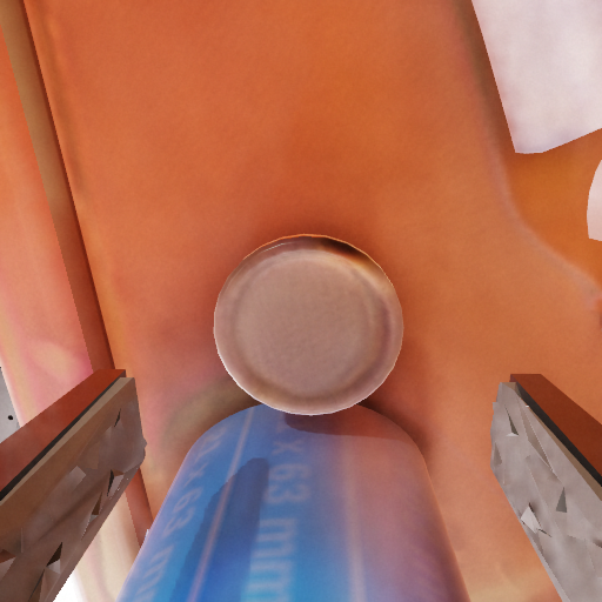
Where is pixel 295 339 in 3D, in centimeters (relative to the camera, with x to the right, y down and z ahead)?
(-0.1, 0.8, 9.7)

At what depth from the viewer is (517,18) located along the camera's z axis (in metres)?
0.074

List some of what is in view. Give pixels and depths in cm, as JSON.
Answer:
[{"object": "small cup", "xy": [322, 313], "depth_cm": 9.4}]

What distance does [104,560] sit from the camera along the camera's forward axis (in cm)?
13.8

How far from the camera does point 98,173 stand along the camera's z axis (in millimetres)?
113

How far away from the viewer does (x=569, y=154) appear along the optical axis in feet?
0.347

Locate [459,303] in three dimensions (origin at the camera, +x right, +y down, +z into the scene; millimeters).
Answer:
(42, 1, 118)

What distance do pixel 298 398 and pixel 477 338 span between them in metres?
0.054

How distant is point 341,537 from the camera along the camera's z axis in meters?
0.079

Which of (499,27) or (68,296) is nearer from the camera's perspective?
(499,27)

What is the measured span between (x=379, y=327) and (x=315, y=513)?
0.039 meters

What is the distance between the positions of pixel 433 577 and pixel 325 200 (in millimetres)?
84

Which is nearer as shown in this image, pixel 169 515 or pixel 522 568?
pixel 169 515

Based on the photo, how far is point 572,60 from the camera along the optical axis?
7.1 cm

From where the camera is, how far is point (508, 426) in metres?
0.061

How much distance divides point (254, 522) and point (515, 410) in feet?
0.171

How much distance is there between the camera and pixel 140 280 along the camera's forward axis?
0.121 metres

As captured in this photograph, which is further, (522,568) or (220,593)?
(522,568)
